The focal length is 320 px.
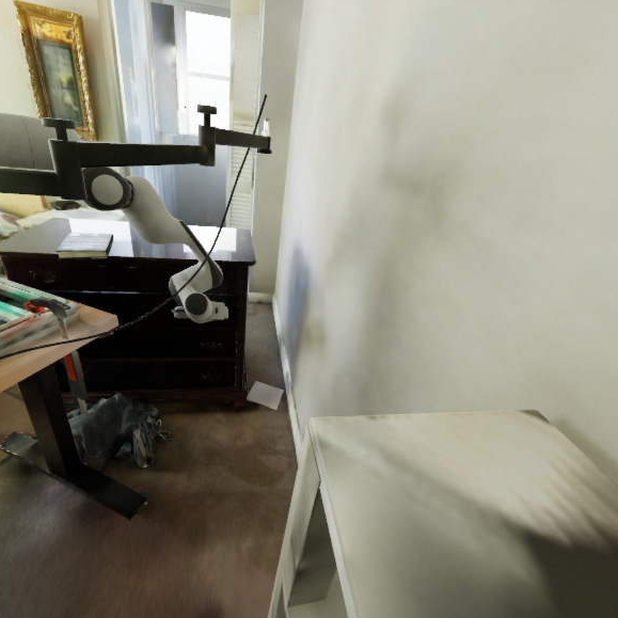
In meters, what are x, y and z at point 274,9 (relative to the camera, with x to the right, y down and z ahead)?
(-0.209, -1.688, 1.745)

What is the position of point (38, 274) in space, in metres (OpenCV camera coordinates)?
(-0.975, -0.122, 1.050)

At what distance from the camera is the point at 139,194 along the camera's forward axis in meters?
0.794

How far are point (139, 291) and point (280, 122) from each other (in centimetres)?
150.0

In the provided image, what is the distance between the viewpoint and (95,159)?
12.84 inches

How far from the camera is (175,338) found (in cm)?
129.9

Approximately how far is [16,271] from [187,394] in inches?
32.03

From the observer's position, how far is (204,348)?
1344mm

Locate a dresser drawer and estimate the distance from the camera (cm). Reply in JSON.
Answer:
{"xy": [205, 371], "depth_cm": 142.2}

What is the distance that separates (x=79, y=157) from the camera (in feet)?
1.023

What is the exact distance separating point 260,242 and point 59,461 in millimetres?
1780

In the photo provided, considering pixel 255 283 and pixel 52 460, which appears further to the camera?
pixel 255 283

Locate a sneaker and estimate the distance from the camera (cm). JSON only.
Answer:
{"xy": [139, 434], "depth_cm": 122.7}

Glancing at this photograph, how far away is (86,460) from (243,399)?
66.1 centimetres

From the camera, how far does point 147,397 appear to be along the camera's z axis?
4.565 ft

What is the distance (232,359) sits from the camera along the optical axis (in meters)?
1.413

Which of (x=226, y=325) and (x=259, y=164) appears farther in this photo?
(x=259, y=164)

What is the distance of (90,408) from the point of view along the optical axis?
1.277 m
